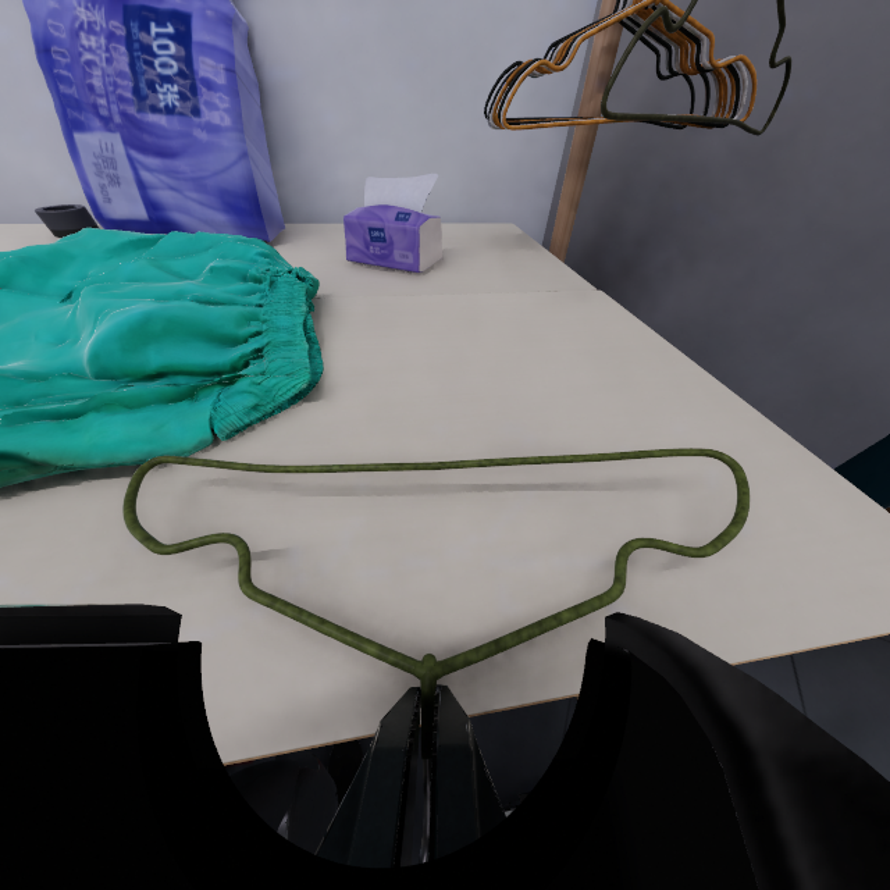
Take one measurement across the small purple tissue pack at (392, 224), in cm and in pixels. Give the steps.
True size ≈ 13.8 cm
Edge pixels: (343, 227), (440, 222)
Size in the image = sqrt((440 - 343)^2 + (227 - 222)^2) = 97 px
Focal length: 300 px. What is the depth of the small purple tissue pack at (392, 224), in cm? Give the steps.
Distance = focal length * true size / size in the image = 300 * 13.8 / 97 = 42.7 cm
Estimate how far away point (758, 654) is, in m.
0.125
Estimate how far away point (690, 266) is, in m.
0.591
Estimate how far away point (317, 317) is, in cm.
32.7
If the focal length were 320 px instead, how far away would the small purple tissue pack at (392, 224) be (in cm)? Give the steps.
Distance = focal length * true size / size in the image = 320 * 13.8 / 97 = 45.5 cm
